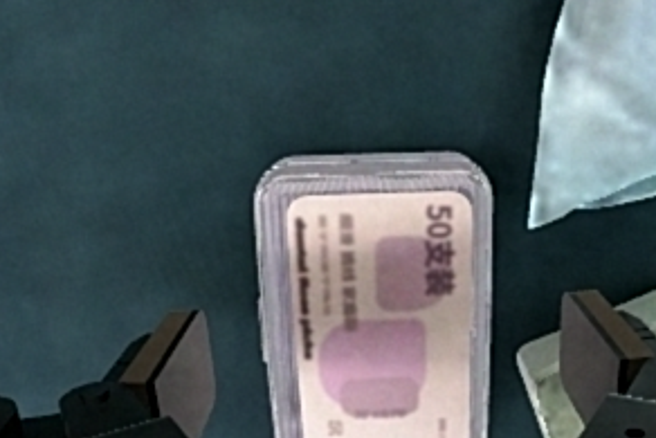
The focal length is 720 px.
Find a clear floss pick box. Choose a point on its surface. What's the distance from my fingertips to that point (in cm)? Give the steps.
Where the fingertips would meet: at (385, 341), depth ≈ 15.1 cm
Clear floss pick box: at (331, 281), depth ≈ 17.0 cm
Forward = object depth − fingertip depth = 17.0 − 15.1 = 1.9 cm
Right of the fingertips ≈ -1.4 cm
Down from the fingertips ≈ -1.1 cm
Total distance = √(forward² + right² + down²) = √(1.9² + (-1.4)² + (-1.1)²) = 2.6 cm
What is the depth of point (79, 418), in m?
0.094
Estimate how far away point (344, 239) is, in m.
0.168
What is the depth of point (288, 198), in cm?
17.0
